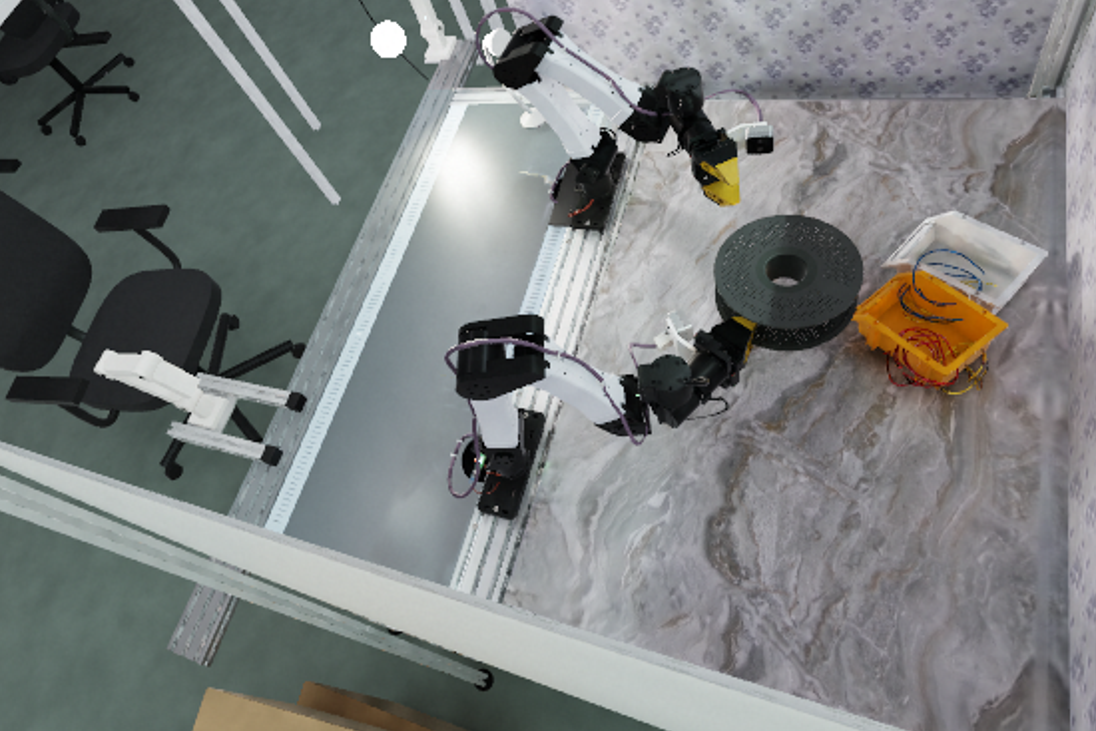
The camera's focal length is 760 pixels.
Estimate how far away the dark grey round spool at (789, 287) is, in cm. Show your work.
Physical size ≈ 20.5 cm
Opposite edges: (789, 215), (789, 350)
Apparent size = 350 - 215 = 135 px
Distance = focal length * physical size / apparent size = 760 * 20.5 / 135 = 115.4 cm
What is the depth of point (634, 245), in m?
1.494
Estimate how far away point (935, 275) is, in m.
1.169
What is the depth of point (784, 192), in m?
1.436
